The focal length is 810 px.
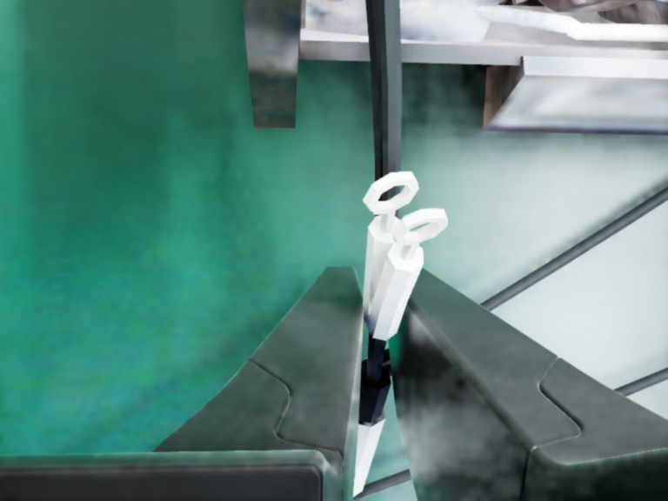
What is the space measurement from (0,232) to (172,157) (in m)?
0.029

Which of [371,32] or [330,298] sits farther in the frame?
[330,298]

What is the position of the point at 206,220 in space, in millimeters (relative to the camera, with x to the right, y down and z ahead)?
(-20, -5, 125)

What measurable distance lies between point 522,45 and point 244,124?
0.049m

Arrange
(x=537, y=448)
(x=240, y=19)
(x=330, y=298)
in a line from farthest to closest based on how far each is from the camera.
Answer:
(x=240, y=19), (x=330, y=298), (x=537, y=448)

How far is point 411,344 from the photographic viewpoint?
0.313ft

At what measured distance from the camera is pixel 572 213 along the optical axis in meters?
0.128

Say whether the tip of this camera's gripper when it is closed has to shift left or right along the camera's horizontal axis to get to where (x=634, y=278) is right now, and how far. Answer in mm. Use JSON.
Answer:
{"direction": "right", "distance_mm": 45}

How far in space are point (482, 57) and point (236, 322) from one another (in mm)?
62

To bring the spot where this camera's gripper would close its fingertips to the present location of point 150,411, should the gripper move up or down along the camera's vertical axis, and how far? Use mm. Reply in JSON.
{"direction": "down", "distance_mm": 19}

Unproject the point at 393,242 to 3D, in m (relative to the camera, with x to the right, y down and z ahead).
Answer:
(0.006, -0.001, 0.081)

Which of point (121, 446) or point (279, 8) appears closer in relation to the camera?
point (279, 8)

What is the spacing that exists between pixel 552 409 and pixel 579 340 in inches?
2.64

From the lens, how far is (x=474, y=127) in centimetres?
12.5

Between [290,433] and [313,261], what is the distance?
0.064 meters

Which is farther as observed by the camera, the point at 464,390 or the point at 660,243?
the point at 660,243

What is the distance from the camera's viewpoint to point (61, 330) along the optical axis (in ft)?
0.419

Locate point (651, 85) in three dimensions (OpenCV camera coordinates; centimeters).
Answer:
(3.5, -1.8, 8.9)

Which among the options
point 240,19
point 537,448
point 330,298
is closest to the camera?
point 537,448

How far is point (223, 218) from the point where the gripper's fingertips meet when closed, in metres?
0.027

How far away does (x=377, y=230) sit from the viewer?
0.082 meters

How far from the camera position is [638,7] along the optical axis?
0.097 metres

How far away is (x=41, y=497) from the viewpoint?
3.8 centimetres

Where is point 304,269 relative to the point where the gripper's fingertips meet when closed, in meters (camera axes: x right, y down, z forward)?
(-0.009, -0.004, 0.013)

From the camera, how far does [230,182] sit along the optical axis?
0.408ft

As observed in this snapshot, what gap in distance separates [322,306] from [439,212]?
0.083 feet

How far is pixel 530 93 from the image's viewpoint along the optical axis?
0.091 m
